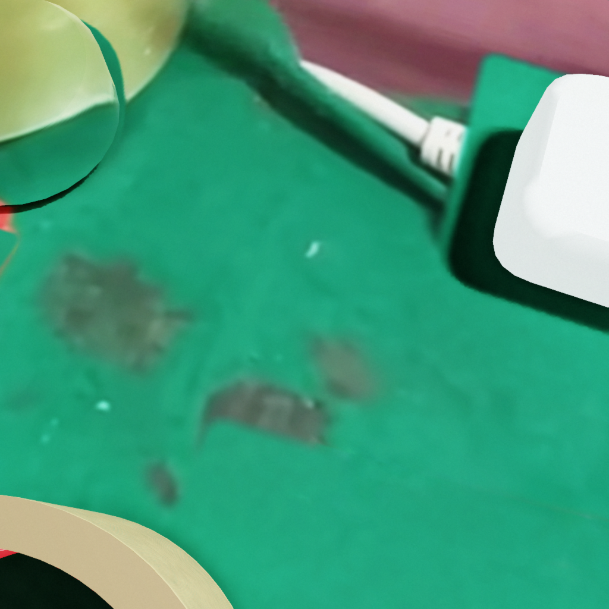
Operator: Kindly provide the distance between pixel (22, 16) and pixel (606, 228). [inches]
Robot: 5.9
Operator: How far does pixel (527, 234) lie from the point of view of this shot (inches)?
Robot: 5.7
Operator: Give me the direct distance from pixel (173, 548) to pixel (13, 5). [inches]
Robot: 5.4
Operator: In this picture, how far from the camera is pixel (22, 16) (inches)?
Robot: 6.4
Operator: Would you say pixel (27, 47) or pixel (173, 548) is farther from the camera?
Robot: pixel (27, 47)
Operator: How far does pixel (606, 228) lie from the point of view of this shot (inches)?
Robot: 5.5
Operator: Which is closest to the camera between pixel (198, 566) and pixel (13, 5)?
Robot: pixel (198, 566)
